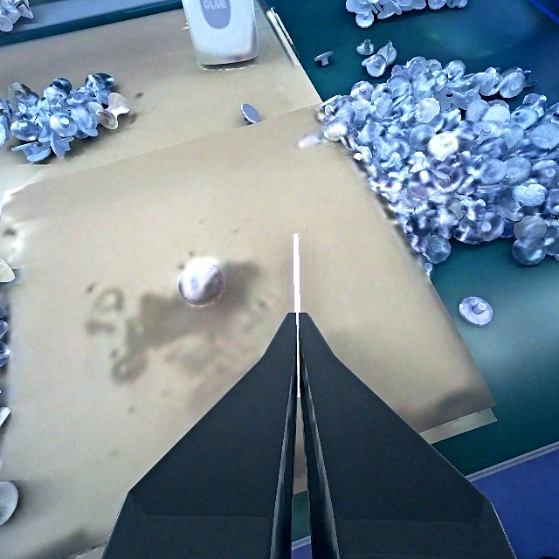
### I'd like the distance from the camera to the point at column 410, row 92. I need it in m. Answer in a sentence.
The distance from the camera to the point at column 410, row 92 is 0.193 meters.

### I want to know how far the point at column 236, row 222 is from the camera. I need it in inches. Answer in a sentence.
The distance from the camera to the point at column 236, row 222 is 6.4 inches.

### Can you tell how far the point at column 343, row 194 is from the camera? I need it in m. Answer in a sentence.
The distance between the lens and the point at column 343, row 194 is 0.167 meters.

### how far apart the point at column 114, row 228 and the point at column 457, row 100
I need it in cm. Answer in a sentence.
The estimated distance from the point at column 457, row 100 to the point at column 114, row 228 is 21.3 centimeters.

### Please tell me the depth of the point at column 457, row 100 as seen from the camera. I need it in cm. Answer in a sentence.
The camera sees the point at column 457, row 100 at a depth of 20.1 centimeters.

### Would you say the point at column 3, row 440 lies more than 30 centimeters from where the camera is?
Nope

